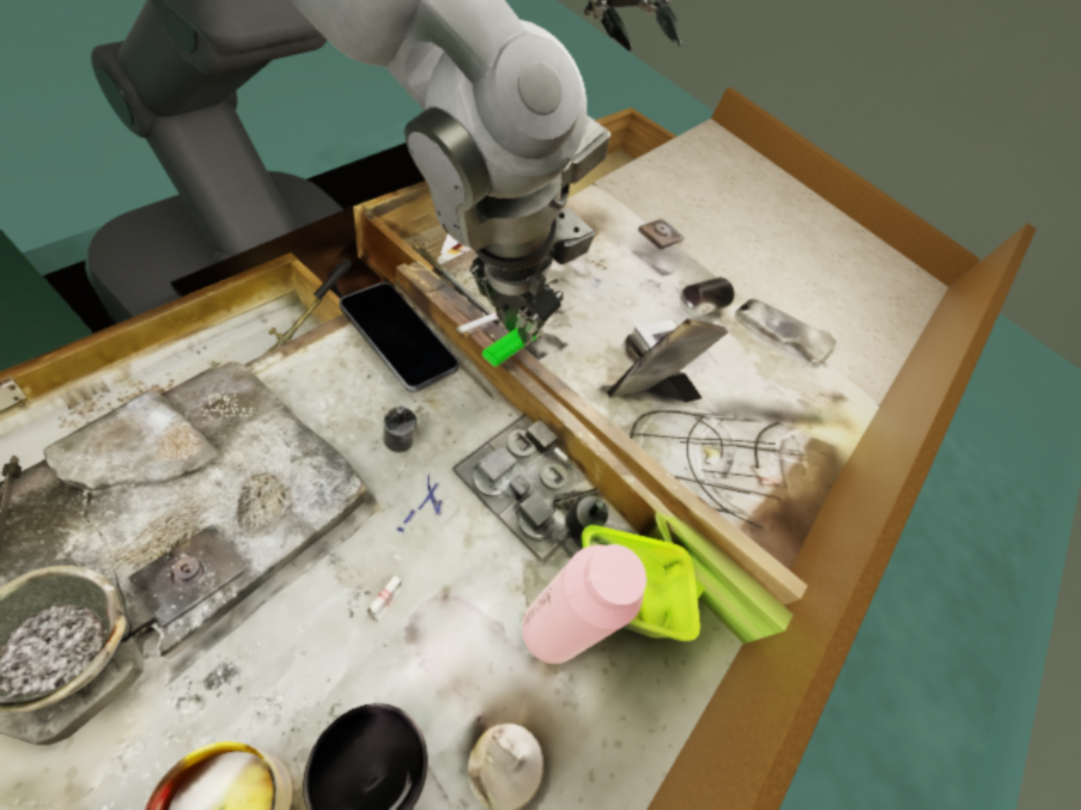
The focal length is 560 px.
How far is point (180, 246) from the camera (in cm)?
124.5
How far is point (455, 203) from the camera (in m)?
0.34
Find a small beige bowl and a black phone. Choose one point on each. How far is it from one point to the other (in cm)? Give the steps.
Small beige bowl: pixel (503, 768), depth ~ 46.7 cm
Black phone: pixel (414, 367), depth ~ 65.5 cm
Difference across the image ~ 36.6 cm
Depth difference = 65.5 - 46.7 = 18.8 cm
Distance = sqrt(difference across the image**2 + depth difference**2) = sqrt(36.6**2 + 18.8**2) = 41.1 cm
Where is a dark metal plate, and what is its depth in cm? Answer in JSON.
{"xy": [221, 563], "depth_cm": 47.5}
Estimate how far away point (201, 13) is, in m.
0.68
